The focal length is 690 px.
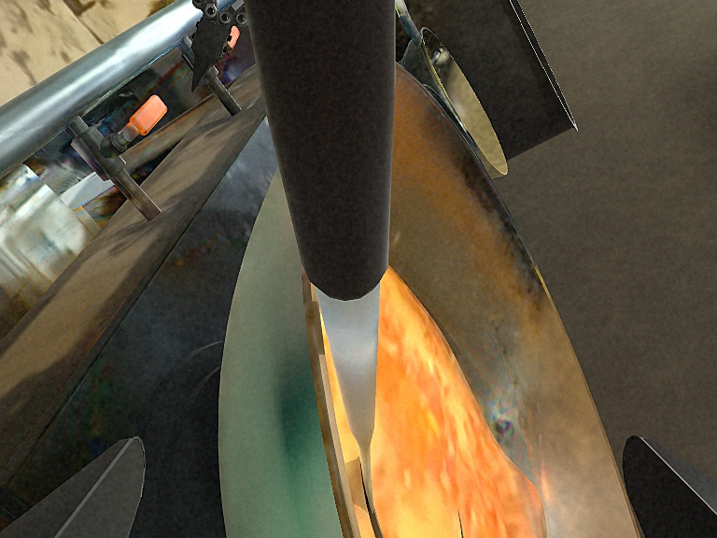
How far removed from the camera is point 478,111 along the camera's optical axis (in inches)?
44.63

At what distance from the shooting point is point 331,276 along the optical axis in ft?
0.525

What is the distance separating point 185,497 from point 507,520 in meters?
0.319

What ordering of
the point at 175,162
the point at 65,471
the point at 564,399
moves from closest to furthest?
1. the point at 65,471
2. the point at 564,399
3. the point at 175,162

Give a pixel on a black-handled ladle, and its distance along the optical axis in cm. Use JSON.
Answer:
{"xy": [339, 173], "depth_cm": 12.6}

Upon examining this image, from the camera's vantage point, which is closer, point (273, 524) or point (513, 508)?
point (273, 524)

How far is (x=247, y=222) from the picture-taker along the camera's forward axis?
55.4 cm

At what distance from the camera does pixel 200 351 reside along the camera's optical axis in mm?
424

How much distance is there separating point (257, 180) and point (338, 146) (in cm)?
49.0

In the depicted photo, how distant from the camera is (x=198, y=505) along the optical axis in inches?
14.33

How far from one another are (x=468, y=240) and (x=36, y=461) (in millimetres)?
380

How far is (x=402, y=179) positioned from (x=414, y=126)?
0.144ft

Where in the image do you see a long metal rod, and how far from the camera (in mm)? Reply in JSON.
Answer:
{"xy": [4, 138], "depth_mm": 456}

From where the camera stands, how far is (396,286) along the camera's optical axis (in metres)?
0.537

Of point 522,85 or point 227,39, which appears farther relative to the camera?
point 522,85

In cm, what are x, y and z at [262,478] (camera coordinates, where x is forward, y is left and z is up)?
(22.1, 3.1, -6.7)

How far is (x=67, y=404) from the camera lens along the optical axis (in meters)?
0.330

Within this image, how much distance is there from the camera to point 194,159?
70.7cm

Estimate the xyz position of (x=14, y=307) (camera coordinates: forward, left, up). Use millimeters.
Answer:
(925, 464, -52)
